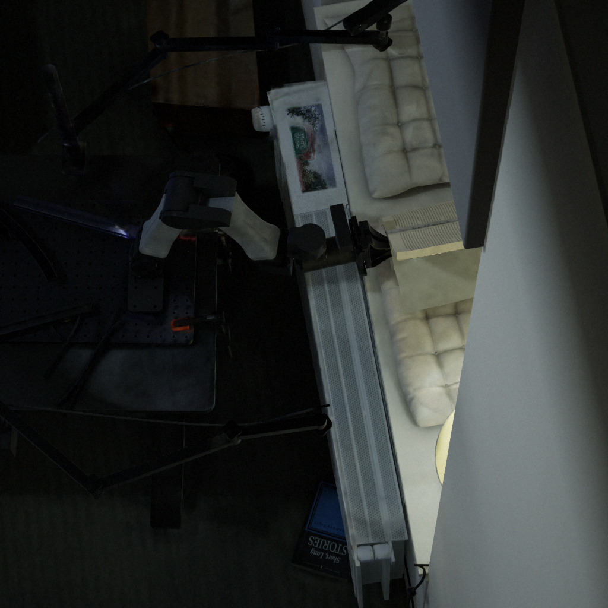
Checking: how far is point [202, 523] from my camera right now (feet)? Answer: It's 14.5 feet away.
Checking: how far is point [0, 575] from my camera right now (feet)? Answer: It's 14.4 feet away.
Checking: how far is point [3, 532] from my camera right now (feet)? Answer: It's 14.5 feet away.
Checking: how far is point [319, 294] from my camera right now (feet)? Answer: It's 13.2 feet away.
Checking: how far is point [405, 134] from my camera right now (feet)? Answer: It's 12.6 feet away.
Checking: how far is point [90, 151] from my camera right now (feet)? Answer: It's 15.6 feet away.
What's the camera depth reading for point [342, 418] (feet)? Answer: It's roughly 12.9 feet from the lens.
